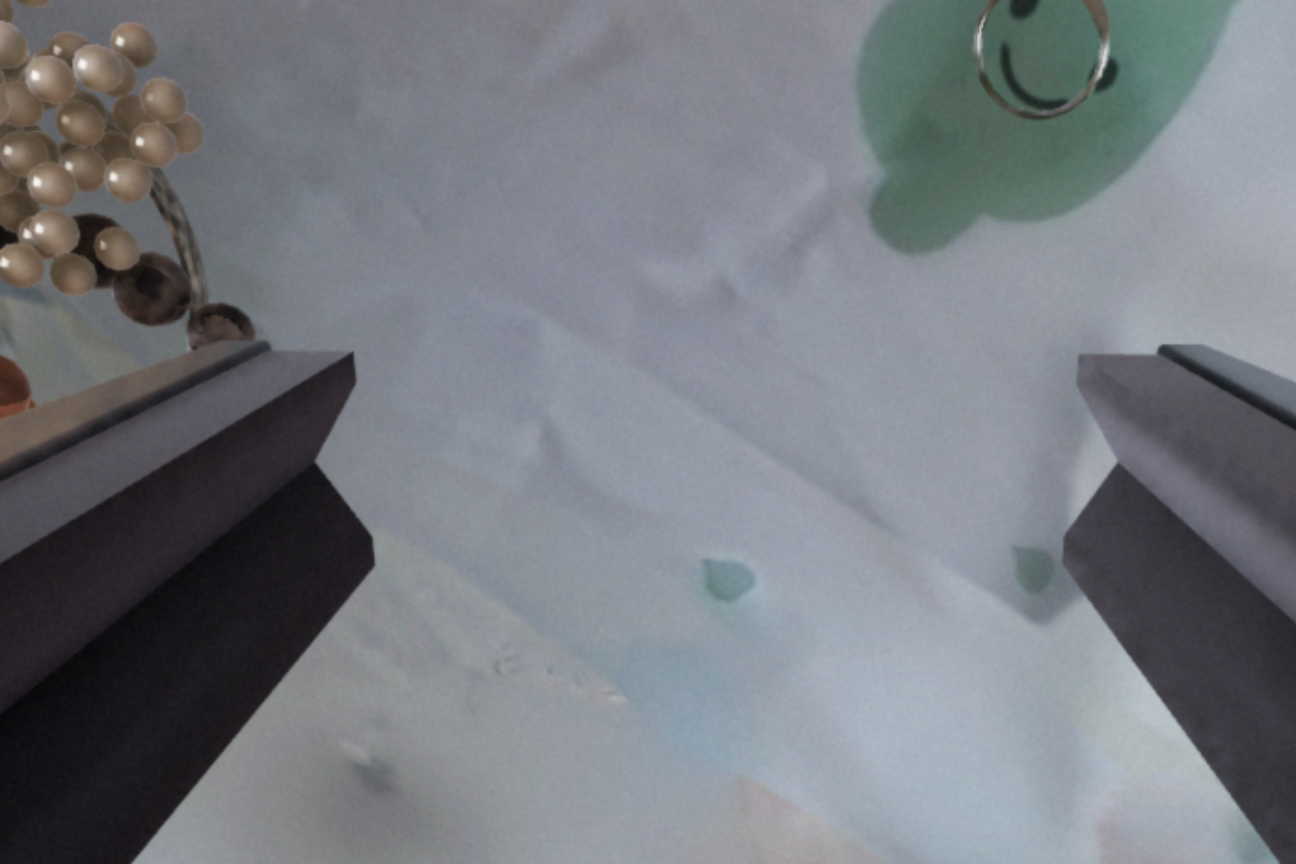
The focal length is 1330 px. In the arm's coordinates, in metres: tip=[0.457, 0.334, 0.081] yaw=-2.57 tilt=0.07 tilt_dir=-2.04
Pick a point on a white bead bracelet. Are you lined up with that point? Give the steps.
White bead bracelet: at (0, 168)
Spot straight below the gripper: (697, 346)
Offset right in the image ≈ -0.084 m
Offset up in the image ≈ 0.024 m
Image right, in the arm's axes = (cos(yaw), sin(yaw)) = (cos(-2.57), sin(-2.57)) = (-0.841, -0.541)
Image up, in the arm's axes = (-sin(yaw), cos(yaw)) = (0.541, -0.841)
Move = offset right × image right + offset up × image up = -0.084 × (-0.841, -0.541) + 0.024 × (0.541, -0.841) = (0.084, 0.025) m
New position = tip + move = (0.457, 0.334) + (0.084, 0.025) = (0.541, 0.359) m
Length of the move = √(0.084² + 0.025²) = 0.088 m
Lined up (within 0.02 m)? 0.088 ≥ 0.02, so no
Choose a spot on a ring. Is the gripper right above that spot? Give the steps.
Ring: at (1103, 25)
Spot straight below the gripper: (697, 346)
Offset right in the image ≈ 0.060 m
Offset up in the image ≈ 0.045 m
Image right, in the arm's axes = (cos(yaw), sin(yaw)) = (cos(-2.57), sin(-2.57)) = (-0.841, -0.541)
Image up, in the arm's axes = (-sin(yaw), cos(yaw)) = (0.541, -0.841)
Move = offset right × image right + offset up × image up = 0.060 × (-0.841, -0.541) + 0.045 × (0.541, -0.841) = (-0.026, -0.070) m
New position = tip + move = (0.457, 0.334) + (-0.026, -0.070) = (0.431, 0.264) m
Length of the move = √((-0.026)² + (-0.070)²) = 0.075 m
Lined up (within 0.02 m)? 0.075 ≥ 0.02, so no
